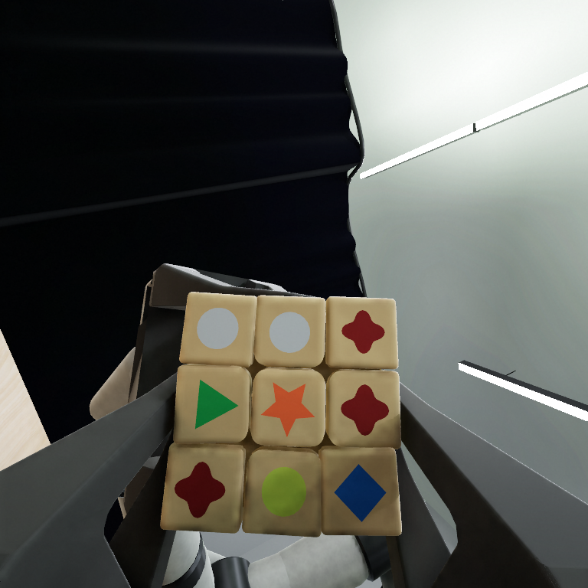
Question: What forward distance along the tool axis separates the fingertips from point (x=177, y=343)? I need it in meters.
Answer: about 0.028m

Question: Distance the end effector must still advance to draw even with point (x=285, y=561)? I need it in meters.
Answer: about 0.100m

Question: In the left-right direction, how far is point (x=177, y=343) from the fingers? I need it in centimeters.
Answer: left 5.3cm

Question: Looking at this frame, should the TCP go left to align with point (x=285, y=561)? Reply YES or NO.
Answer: YES

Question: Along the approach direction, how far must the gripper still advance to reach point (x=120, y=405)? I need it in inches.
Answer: about 2.2in

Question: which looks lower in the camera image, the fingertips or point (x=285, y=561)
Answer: point (x=285, y=561)

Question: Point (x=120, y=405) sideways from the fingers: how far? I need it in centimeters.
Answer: left 11.5cm

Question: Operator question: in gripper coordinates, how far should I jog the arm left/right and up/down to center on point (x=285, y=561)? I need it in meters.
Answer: left 0.010m; down 0.430m

